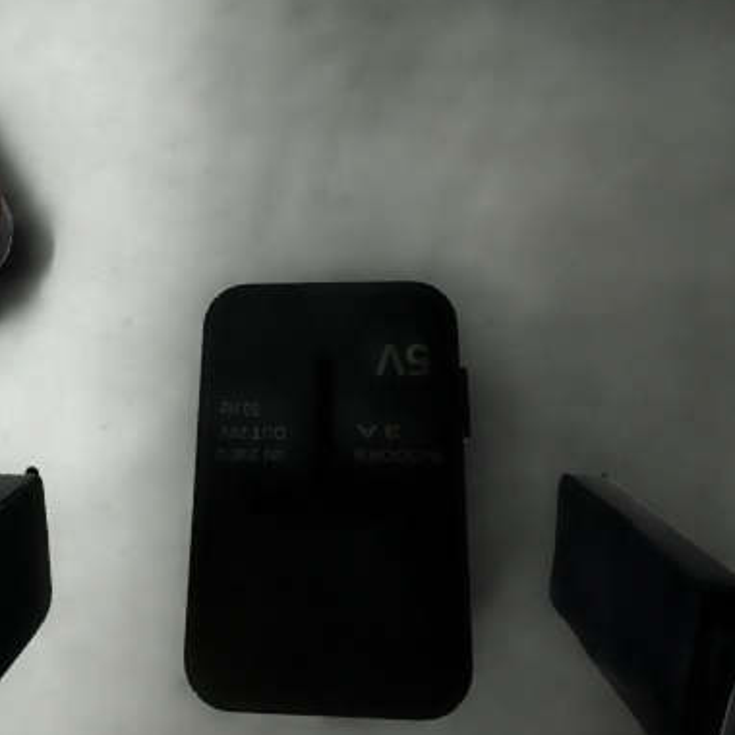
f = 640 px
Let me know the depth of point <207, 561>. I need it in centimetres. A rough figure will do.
11cm
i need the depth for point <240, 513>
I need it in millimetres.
109mm
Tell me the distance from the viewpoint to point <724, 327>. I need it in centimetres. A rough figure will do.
16cm
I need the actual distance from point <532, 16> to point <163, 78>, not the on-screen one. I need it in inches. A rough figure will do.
4in
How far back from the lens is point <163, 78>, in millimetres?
180mm
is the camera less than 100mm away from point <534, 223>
Nope
